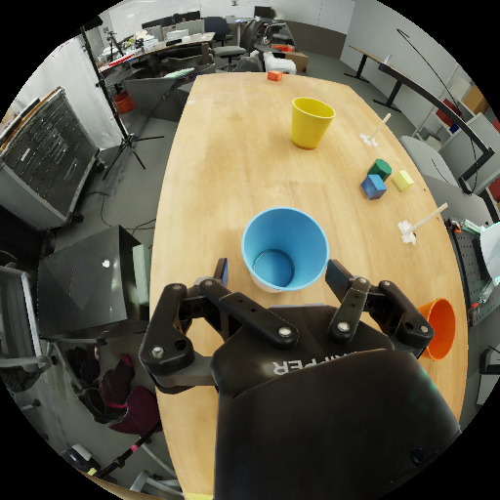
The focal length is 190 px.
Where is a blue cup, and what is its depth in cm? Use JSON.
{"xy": [290, 253], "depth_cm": 23.5}
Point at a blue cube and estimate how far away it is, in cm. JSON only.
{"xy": [372, 187], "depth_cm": 27.1}
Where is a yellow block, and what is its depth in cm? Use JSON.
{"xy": [398, 181], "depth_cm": 29.6}
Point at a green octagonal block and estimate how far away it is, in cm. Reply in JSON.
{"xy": [383, 172], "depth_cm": 27.2}
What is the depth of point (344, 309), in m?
0.082
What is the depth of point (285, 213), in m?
0.180
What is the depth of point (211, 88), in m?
0.427
